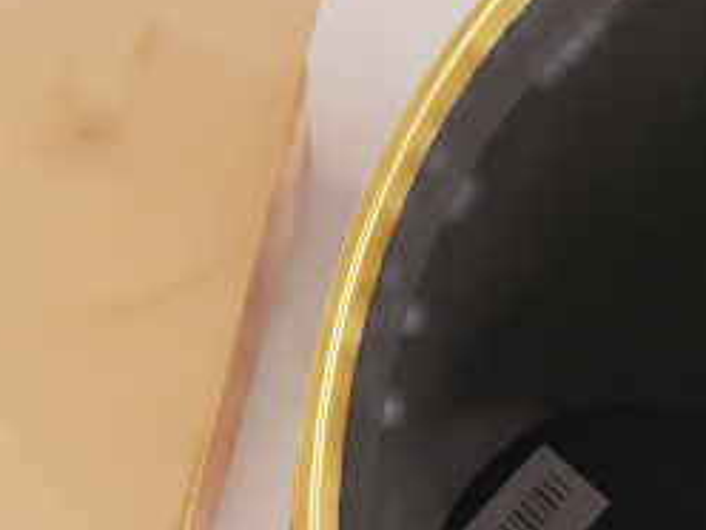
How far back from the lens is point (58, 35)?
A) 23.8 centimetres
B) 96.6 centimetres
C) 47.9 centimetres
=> C)
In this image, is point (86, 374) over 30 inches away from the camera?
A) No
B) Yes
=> A)
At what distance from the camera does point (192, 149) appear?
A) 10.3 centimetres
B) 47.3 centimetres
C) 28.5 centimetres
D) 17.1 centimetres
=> B)
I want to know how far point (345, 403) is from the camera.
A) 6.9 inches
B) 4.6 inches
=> B)
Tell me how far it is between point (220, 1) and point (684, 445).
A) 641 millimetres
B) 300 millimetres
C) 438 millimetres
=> B)
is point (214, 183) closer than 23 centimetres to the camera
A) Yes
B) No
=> B)
